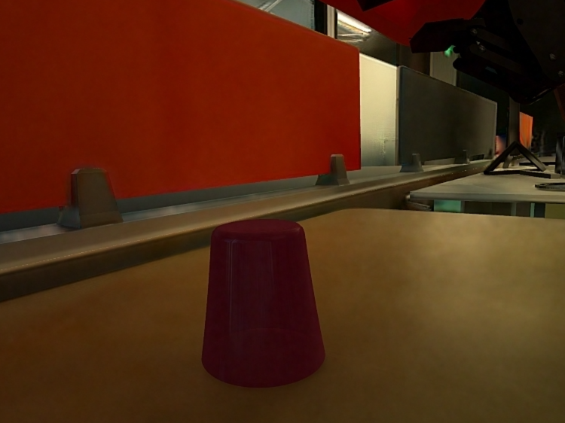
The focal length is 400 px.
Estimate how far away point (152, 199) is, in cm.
108.4
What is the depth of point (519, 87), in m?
0.22
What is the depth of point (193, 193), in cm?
125.0
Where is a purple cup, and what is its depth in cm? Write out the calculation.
Pixel: (242, 341)
Opposite edges: (263, 219), (263, 387)
Size in pixels = 387 - 219 = 168 px
Real size ≈ 9.5 cm
Depth = focal length · real size / size in pixels = 400 · 9.5 / 168 = 22.6 cm
